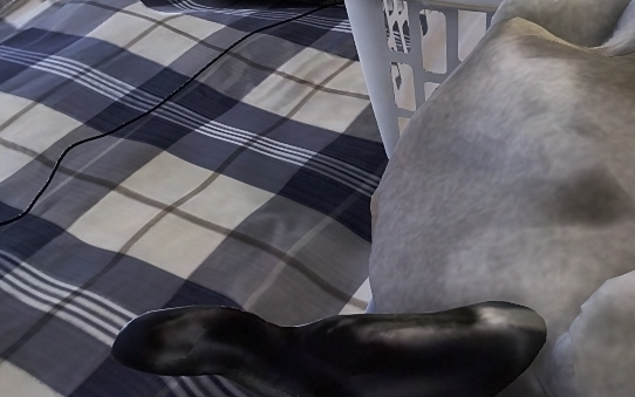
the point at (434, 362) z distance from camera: 15.1 cm
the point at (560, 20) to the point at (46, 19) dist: 102.0 cm
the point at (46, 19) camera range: 110.0 cm
